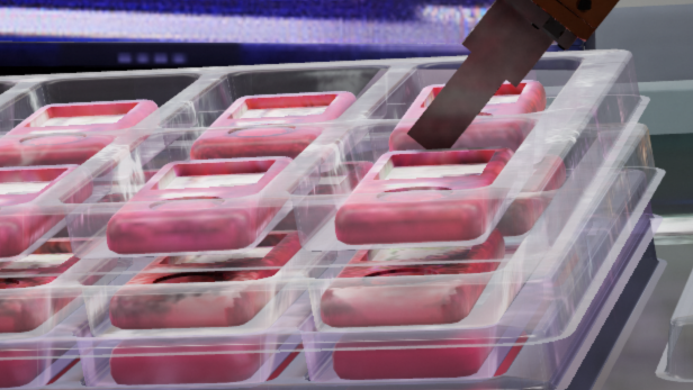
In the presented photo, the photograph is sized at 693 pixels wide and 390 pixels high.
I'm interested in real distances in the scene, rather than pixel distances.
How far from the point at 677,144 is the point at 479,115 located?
0.550 m

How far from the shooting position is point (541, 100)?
1.400 meters

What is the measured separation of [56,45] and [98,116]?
212mm

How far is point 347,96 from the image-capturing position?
4.645 feet

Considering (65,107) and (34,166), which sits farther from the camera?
(65,107)

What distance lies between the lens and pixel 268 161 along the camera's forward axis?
1.280 metres

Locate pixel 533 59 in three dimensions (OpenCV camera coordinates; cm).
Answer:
(6.8, -4.9, 127.1)

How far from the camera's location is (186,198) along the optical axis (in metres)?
1.219

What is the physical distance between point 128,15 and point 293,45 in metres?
0.083

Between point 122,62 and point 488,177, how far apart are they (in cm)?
44.8

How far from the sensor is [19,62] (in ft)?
5.411

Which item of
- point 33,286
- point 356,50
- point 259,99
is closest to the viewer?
point 33,286

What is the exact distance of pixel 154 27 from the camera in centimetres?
163.1

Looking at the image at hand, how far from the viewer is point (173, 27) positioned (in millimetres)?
1628

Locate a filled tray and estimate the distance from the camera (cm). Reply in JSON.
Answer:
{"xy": [402, 372], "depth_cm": 116.4}

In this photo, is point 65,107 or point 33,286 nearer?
point 33,286

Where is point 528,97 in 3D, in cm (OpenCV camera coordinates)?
(7.1, -3.8, 137.9)

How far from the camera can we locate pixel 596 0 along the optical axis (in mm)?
1201
